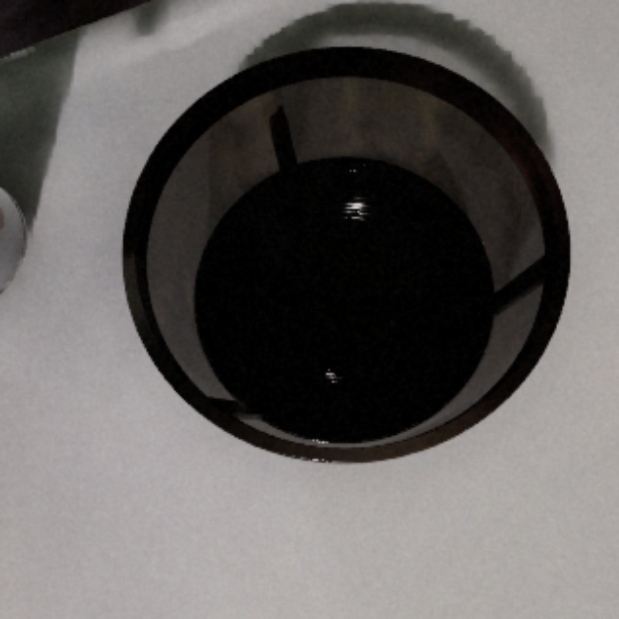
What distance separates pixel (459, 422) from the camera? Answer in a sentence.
Its depth is about 154 mm.
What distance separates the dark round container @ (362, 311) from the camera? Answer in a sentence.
Its depth is about 207 mm.
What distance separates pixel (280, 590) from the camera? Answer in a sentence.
Its depth is about 195 mm.
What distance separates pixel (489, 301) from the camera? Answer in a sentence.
Its depth is about 204 mm.
